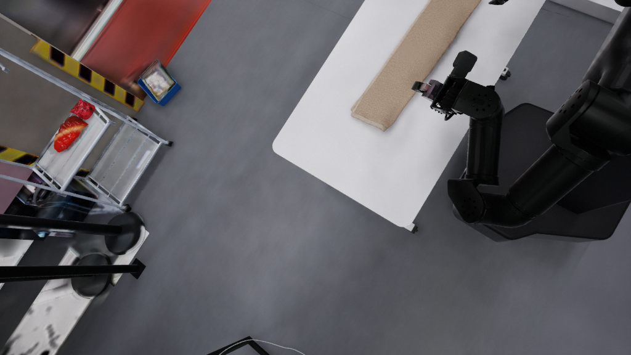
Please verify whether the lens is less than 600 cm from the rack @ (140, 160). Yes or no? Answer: yes
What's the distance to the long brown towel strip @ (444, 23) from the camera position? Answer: about 131 cm
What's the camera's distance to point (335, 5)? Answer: about 240 cm
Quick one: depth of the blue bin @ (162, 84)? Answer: about 251 cm
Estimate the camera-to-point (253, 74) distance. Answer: about 244 cm
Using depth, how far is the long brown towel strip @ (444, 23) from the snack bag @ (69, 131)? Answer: about 208 cm
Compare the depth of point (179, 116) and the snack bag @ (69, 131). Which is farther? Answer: point (179, 116)
